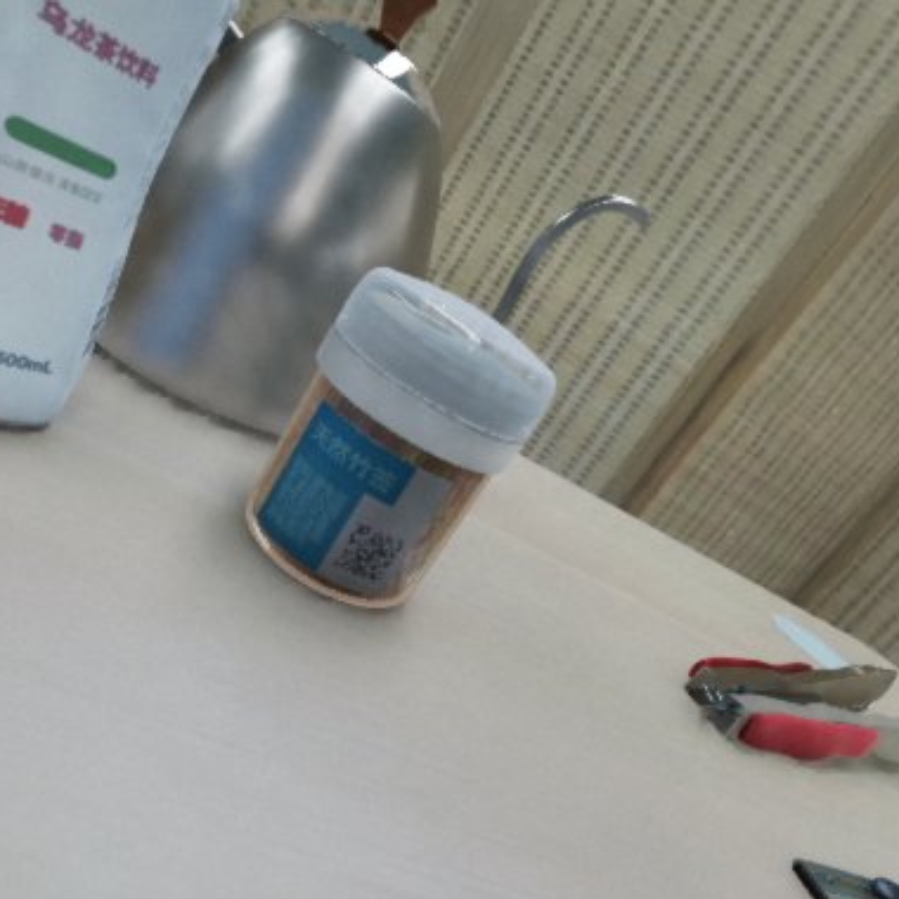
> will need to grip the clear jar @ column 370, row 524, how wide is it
Around 6.1 cm
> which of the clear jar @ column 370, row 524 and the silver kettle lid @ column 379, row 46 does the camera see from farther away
The silver kettle lid
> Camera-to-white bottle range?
Around 15.1 cm
